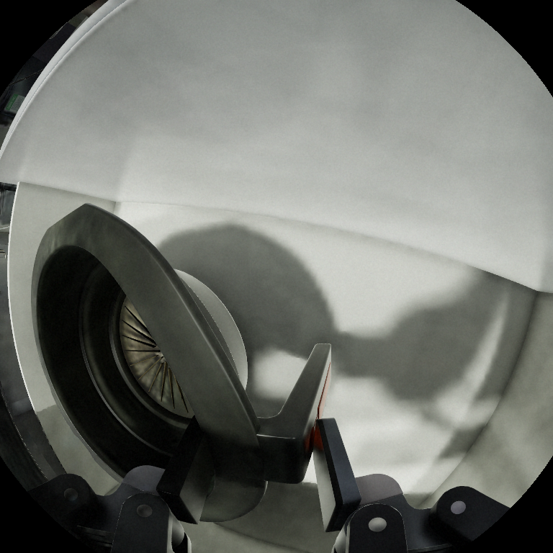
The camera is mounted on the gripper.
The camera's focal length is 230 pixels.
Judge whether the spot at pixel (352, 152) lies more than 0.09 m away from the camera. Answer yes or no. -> no
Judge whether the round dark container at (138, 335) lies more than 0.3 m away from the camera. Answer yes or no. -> no
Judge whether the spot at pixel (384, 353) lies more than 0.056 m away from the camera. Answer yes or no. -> yes
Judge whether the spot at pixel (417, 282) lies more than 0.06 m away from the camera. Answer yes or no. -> yes
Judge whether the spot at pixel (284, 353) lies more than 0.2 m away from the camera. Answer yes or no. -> no
